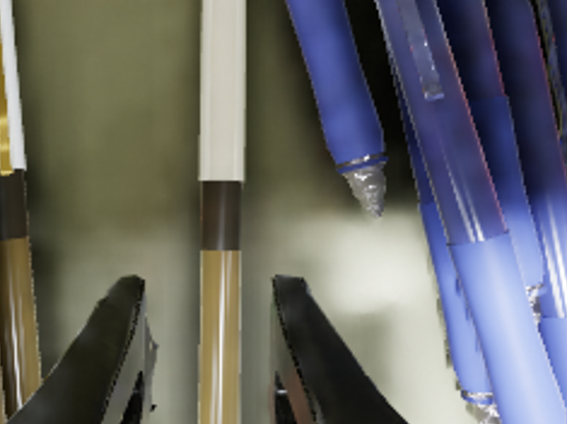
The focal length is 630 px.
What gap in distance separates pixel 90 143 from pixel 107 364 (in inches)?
3.05

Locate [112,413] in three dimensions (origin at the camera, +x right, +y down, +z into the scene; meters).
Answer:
(-0.019, 0.022, 0.071)

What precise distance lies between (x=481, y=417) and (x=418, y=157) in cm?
5.7

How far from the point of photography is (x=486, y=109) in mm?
142

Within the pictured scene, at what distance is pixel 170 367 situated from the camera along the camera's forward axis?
5.64 inches

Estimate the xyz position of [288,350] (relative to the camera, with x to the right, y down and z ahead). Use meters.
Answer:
(0.000, 0.017, 0.082)

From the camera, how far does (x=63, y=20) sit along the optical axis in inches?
5.48

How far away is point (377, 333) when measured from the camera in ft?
0.49

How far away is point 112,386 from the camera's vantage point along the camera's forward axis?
71 millimetres

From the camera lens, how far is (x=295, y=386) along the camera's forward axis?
0.258 feet

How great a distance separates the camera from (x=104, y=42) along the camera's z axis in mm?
141

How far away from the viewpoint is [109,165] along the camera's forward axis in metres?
0.14

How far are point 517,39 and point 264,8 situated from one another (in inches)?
2.24

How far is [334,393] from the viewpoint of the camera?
0.07m

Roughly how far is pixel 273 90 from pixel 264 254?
0.04m

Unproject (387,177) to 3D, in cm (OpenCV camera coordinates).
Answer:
(2.3, -0.9, 15.1)
